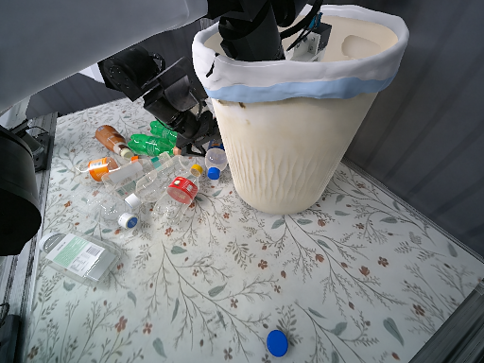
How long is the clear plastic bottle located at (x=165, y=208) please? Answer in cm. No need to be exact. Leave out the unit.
15
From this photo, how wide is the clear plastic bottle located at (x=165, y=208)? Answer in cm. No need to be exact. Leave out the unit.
6
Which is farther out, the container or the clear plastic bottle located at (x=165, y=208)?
clear plastic bottle
